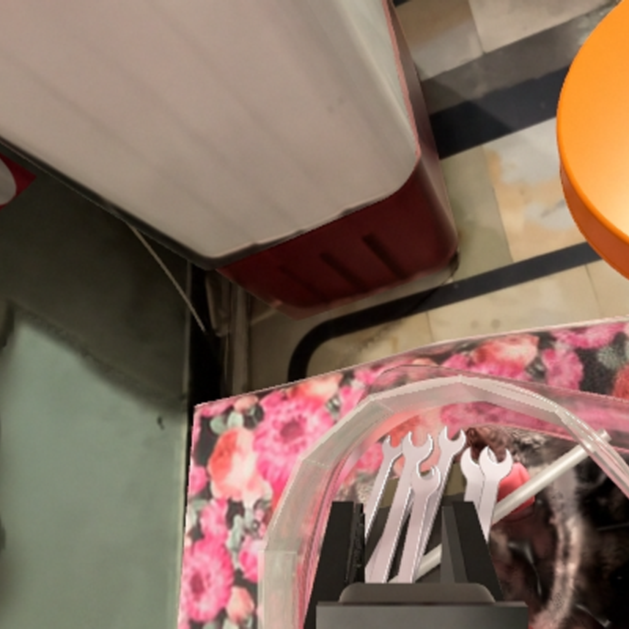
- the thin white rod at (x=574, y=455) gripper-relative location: right: 6 cm / up: 1 cm / forward: 3 cm
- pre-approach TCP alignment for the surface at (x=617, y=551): right: 10 cm / down: 6 cm
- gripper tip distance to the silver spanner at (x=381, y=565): 5 cm
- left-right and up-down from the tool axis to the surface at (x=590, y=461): right: 9 cm / down: 2 cm
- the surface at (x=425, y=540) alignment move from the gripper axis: right: 1 cm / down: 2 cm
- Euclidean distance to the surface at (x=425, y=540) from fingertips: 4 cm
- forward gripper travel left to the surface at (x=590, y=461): 9 cm
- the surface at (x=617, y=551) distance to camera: 26 cm
